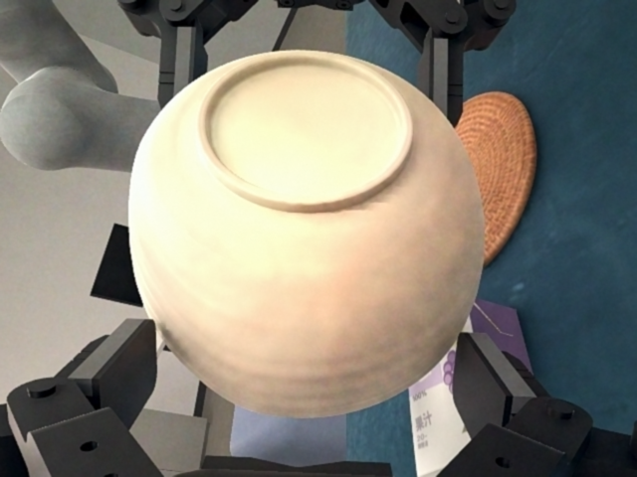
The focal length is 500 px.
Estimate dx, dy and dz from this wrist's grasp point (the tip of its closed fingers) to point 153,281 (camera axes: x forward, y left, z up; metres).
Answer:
(-0.019, 0.039, 0.021)

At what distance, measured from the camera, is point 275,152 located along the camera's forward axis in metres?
0.122

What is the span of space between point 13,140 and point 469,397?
610 millimetres

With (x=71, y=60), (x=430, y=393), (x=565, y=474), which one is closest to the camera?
(x=565, y=474)

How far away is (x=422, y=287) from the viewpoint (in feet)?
0.397

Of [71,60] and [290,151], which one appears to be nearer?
[290,151]

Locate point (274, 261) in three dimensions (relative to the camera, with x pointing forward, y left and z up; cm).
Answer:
(11.1, 1.0, -0.5)

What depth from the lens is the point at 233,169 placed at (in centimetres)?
11.8

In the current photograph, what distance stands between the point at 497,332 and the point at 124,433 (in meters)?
0.245

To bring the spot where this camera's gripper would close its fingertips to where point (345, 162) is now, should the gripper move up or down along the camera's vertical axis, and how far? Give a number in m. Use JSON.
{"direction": "up", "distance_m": 0.051}

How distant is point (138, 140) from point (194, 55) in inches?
20.27

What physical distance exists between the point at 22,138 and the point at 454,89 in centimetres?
54.8

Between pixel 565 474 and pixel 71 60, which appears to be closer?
pixel 565 474

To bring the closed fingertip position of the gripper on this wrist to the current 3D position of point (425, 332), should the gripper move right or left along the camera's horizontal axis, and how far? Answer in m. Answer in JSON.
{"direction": "right", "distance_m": 0.031}

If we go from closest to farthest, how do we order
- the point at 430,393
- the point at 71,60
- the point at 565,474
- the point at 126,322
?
the point at 565,474
the point at 126,322
the point at 430,393
the point at 71,60

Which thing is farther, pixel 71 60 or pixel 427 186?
pixel 71 60

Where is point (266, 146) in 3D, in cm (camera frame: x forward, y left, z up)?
(12.3, 1.3, 2.2)

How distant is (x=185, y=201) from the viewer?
11.7 cm

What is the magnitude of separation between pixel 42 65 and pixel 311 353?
697 mm

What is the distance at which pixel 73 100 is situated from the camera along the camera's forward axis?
594 millimetres

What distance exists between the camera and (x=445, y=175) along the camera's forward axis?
4.94 inches

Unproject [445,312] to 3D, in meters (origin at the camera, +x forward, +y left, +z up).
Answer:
(0.132, -0.033, -0.019)

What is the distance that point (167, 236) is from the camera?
120 mm

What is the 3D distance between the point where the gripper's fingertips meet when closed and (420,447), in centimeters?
17.5

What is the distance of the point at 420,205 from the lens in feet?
0.390

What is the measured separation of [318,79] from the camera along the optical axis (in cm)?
13.7
